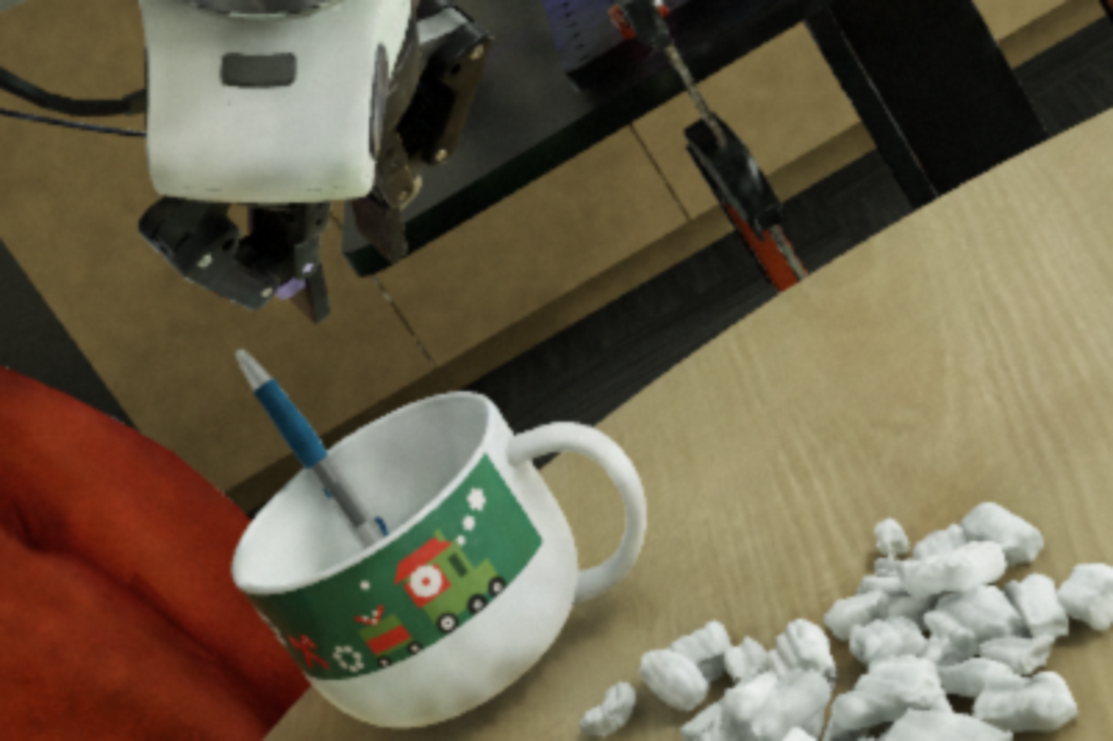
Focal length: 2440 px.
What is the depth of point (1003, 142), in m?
1.299
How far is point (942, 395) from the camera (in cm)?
92.6
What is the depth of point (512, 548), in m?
0.895
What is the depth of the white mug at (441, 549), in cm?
91.3
